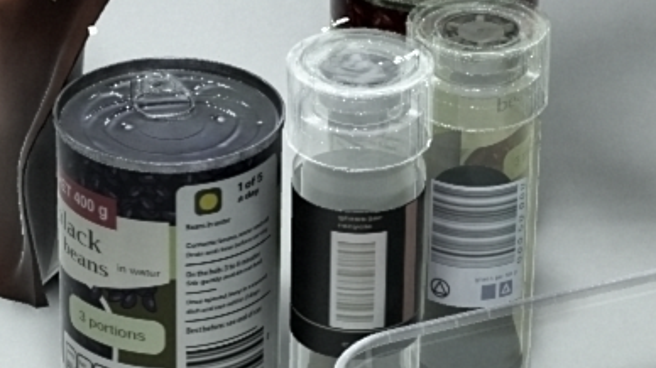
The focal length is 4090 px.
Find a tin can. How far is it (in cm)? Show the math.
Pixel: (200, 360)
Opposite edges: (59, 252), (280, 252)
Size in the image = 280 - 59 = 221 px
Physical size: about 7.2 cm
Distance from the camera = focal length * physical size / size in the image = 4090 * 7.2 / 221 = 133.2 cm
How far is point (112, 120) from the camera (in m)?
1.325
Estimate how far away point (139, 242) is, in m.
1.307
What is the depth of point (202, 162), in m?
1.292
